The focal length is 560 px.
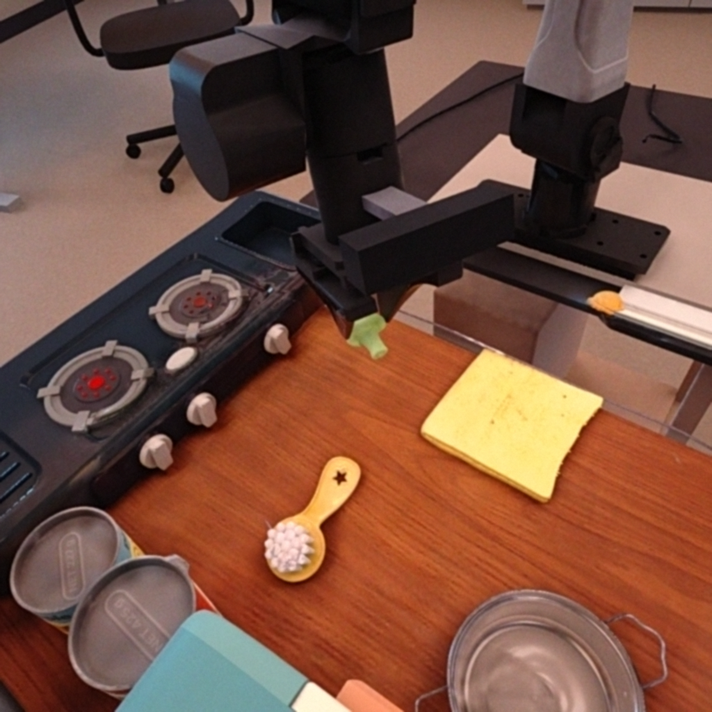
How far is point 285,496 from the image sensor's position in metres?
0.418

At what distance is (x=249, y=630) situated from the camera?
0.356m

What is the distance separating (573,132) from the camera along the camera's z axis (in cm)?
44.6

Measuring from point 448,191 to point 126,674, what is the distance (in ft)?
1.848

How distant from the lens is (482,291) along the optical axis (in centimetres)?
83.9

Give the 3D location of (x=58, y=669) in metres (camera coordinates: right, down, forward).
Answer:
(-0.186, 0.196, 0.352)

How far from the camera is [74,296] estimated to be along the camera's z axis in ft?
5.772

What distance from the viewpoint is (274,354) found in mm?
516

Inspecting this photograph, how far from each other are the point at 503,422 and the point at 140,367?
11.51 inches

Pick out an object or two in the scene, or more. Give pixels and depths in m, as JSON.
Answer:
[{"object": "yellow brush", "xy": [304, 534], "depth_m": 0.363}, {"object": "silver pot", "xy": [524, 640], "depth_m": 0.336}, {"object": "yellow cloth", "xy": [516, 427], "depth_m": 0.427}]

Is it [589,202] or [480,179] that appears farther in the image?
[480,179]

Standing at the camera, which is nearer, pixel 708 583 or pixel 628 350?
pixel 708 583

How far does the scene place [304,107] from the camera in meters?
0.286

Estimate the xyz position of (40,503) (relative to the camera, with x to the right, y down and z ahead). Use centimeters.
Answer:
(-21.4, 10.0, 38.2)

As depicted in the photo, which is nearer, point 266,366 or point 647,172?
point 266,366

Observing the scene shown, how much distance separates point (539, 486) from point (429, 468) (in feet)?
0.259

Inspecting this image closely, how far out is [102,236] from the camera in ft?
6.470

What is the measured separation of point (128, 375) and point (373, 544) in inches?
9.29
